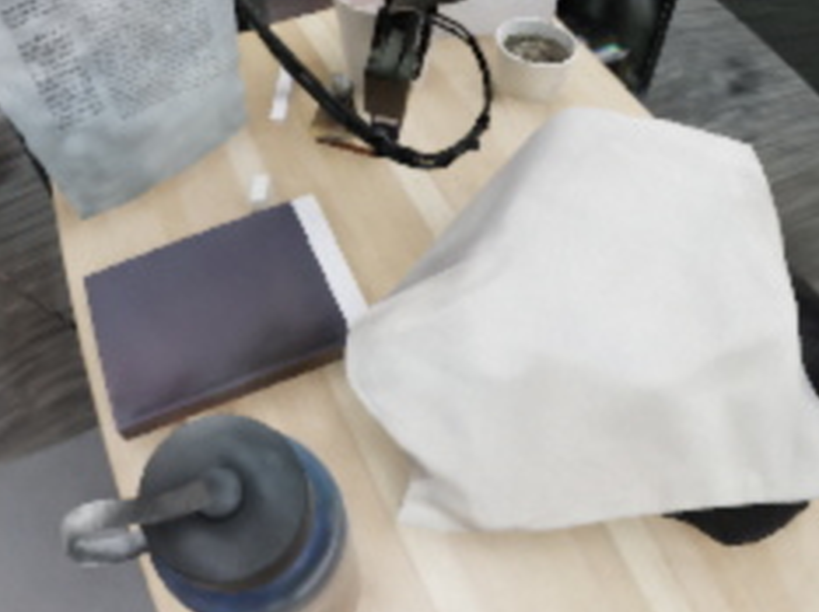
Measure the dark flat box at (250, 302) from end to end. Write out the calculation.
Physical size ≈ 20.7 cm
Opposite edges: (102, 360), (348, 265)
Size in pixels = √((348 - 102)² + (360 - 265)²) = 264 px
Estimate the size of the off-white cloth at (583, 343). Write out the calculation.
Physical size ≈ 25.4 cm
Opposite edges: (518, 147), (640, 513)
Size in pixels = √((640 - 518)² + (513 - 147)²) = 386 px
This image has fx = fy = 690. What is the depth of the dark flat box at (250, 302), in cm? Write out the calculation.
Distance = focal length · physical size / size in pixels = 690 · 20.7 / 264 = 54.1 cm
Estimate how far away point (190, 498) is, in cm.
24.6
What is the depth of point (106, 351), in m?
0.496
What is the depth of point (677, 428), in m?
0.376
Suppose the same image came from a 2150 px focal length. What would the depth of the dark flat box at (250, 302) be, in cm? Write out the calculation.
Distance = focal length · physical size / size in pixels = 2150 · 20.7 / 264 = 168.6 cm
